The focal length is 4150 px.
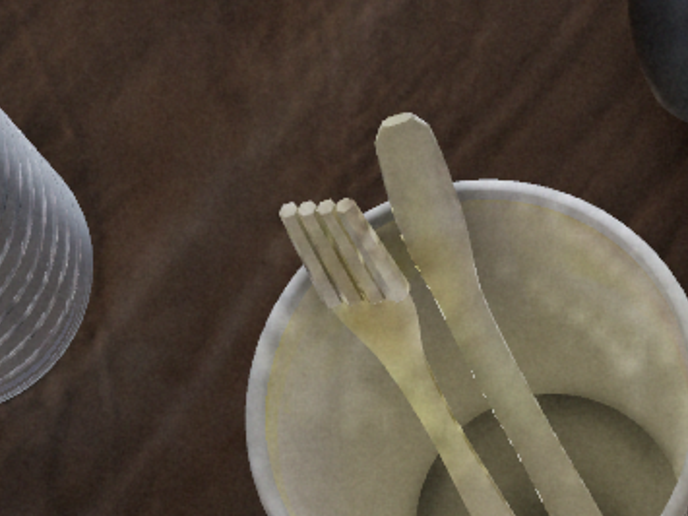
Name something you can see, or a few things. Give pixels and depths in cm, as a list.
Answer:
- knife (423, 212): 77.8 cm
- fork (392, 322): 78.6 cm

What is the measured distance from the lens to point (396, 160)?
765 millimetres

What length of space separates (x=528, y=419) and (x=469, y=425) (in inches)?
2.26

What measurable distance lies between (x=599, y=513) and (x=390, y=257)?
0.351 ft

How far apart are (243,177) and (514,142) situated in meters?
0.06

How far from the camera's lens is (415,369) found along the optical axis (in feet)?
2.62

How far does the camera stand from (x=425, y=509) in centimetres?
88.1

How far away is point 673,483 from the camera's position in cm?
87.4

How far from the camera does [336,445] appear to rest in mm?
828

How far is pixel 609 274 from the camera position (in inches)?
31.46

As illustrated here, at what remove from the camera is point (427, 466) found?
0.88m

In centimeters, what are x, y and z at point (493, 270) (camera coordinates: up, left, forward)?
(-0.2, -2.9, 81.9)

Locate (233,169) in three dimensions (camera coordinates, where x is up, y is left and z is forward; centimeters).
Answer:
(1.9, 2.4, 91.5)

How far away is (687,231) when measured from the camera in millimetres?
894
